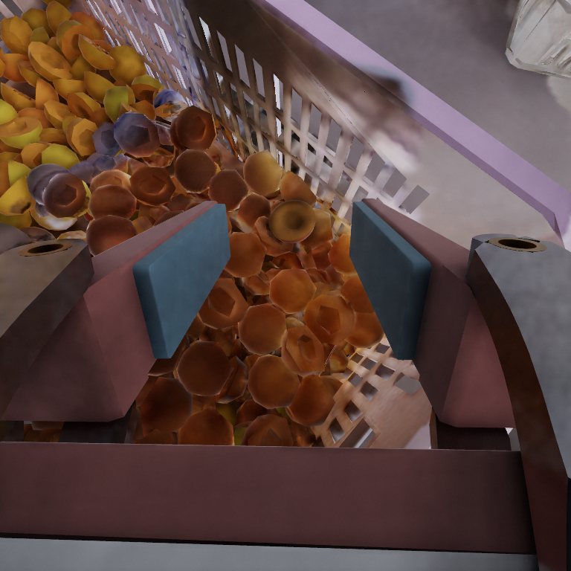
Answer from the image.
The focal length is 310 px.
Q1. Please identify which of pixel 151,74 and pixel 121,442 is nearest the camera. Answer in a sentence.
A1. Between pixel 151,74 and pixel 121,442, the one more in the foreground is pixel 121,442.

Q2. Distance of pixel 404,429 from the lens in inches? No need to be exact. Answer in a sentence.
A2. The scene depth at pixel 404,429 is 5 in.

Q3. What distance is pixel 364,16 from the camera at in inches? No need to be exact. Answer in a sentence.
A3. The camera sees pixel 364,16 at a depth of 17 in.

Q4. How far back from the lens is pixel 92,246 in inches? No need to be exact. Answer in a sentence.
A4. Pixel 92,246 lies at roughly 8 in from the camera.

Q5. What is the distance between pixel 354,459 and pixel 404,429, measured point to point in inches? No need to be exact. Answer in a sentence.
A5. The distance separating pixel 354,459 and pixel 404,429 is roughly 6 in.

